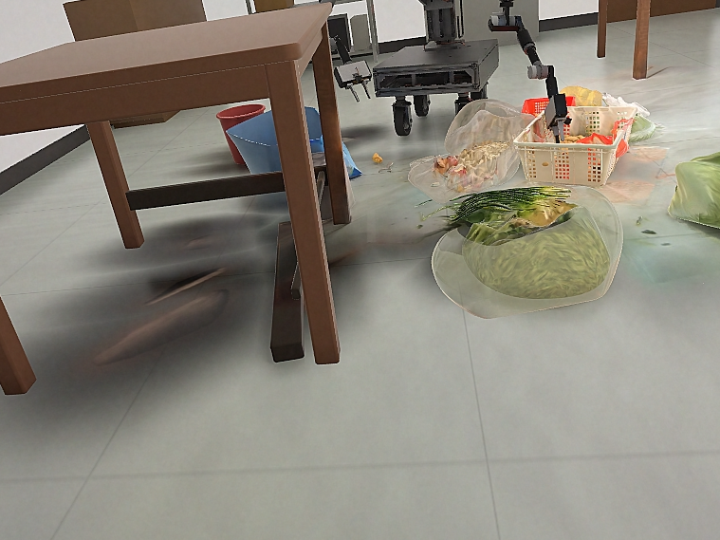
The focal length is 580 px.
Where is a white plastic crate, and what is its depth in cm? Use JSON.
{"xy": [575, 152], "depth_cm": 205.5}
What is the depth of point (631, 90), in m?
3.10
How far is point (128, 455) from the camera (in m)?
1.22
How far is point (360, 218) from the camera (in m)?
2.13
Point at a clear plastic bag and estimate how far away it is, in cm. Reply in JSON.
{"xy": [547, 280], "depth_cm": 140.6}
